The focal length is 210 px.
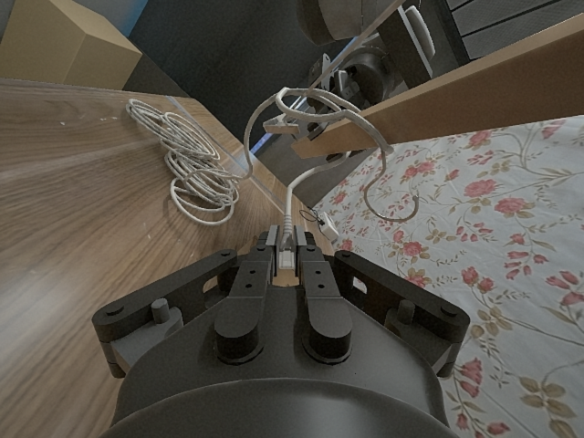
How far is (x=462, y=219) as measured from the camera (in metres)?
0.53

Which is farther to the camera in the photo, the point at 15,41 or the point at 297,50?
the point at 297,50

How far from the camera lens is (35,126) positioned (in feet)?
0.73

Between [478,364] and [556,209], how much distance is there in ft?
1.13

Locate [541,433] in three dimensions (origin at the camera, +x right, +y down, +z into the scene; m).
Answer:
(0.337, 0.290, 0.279)

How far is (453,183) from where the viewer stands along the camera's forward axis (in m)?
0.61

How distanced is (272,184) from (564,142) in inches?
29.49

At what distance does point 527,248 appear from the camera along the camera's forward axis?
405 millimetres

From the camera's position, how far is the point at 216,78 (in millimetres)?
1661

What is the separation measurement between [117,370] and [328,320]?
75mm

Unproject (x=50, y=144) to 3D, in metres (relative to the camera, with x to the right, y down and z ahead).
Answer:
(-0.260, -0.080, 0.222)

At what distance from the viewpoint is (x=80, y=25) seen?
96.5 cm

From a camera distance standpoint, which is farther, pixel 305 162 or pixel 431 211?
pixel 305 162

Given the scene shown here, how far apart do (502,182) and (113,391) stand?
0.78 m

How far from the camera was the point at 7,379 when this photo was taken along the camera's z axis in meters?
0.12

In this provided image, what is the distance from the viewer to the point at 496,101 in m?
0.08

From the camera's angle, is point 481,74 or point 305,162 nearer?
point 481,74

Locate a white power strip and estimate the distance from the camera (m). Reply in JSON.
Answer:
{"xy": [330, 234], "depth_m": 0.849}

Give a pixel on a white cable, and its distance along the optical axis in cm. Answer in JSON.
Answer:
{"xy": [376, 134], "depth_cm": 12.9}
